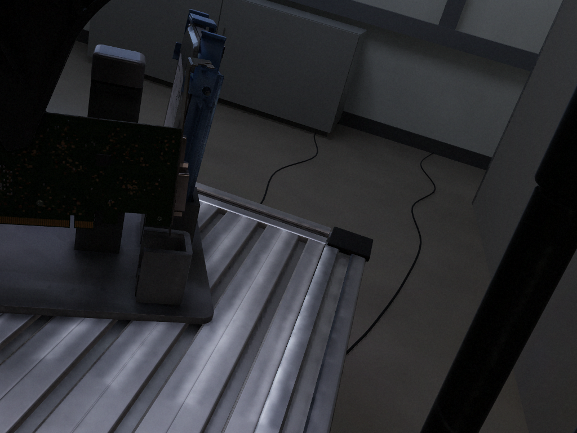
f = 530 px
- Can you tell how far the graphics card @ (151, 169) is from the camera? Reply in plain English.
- I'd say 30.6 cm.
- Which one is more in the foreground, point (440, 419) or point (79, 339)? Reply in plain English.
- Point (79, 339) is closest.
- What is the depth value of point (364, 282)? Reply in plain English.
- About 176.3 cm.
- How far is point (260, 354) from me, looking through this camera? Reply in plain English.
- Around 32.8 cm.
